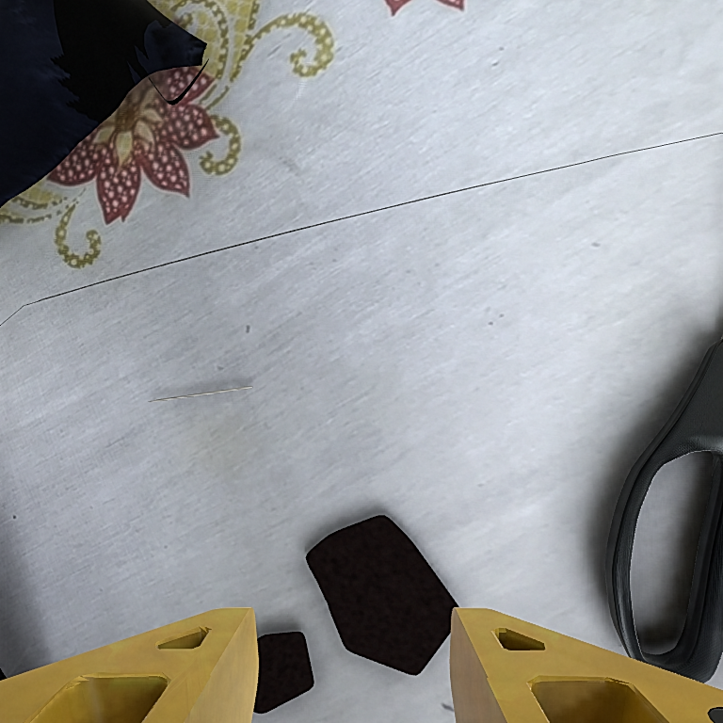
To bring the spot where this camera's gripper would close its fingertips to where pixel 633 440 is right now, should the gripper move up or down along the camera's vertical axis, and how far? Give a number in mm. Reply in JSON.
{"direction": "up", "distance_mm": 19}

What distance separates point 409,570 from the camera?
0.176 metres

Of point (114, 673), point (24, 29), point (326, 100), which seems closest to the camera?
point (114, 673)

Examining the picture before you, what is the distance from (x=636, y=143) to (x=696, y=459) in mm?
89

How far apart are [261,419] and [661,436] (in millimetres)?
113

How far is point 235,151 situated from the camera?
202 mm

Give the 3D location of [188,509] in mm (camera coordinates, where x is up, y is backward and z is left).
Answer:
(-46, -195, 54)

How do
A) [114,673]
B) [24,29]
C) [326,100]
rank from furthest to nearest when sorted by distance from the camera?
[326,100] → [24,29] → [114,673]

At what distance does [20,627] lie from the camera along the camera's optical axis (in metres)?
0.204

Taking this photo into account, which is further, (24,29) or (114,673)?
(24,29)

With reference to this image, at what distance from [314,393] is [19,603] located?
0.398 feet

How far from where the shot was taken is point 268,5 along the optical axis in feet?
0.667

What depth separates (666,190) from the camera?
174 mm

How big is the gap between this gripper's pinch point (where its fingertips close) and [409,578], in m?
0.089

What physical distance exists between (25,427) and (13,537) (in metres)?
0.036

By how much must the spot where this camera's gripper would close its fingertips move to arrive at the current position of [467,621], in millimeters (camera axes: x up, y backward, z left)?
(6, 9, -16)

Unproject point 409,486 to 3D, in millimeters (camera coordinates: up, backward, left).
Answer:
(-36, -182, -14)

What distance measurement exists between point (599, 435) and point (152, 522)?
0.138 metres

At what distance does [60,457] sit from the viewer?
20.6 cm

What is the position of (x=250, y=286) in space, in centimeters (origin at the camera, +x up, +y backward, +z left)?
(2.4, -19.7, 3.5)

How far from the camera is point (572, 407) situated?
17.4cm

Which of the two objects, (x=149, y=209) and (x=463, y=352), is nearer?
(x=463, y=352)

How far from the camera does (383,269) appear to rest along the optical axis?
0.188 meters

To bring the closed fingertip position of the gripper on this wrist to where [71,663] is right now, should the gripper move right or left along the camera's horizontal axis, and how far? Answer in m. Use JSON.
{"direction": "left", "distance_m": 0.032}

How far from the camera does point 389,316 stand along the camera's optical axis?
0.187 meters

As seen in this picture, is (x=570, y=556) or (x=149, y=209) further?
(x=149, y=209)

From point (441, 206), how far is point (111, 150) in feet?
0.375
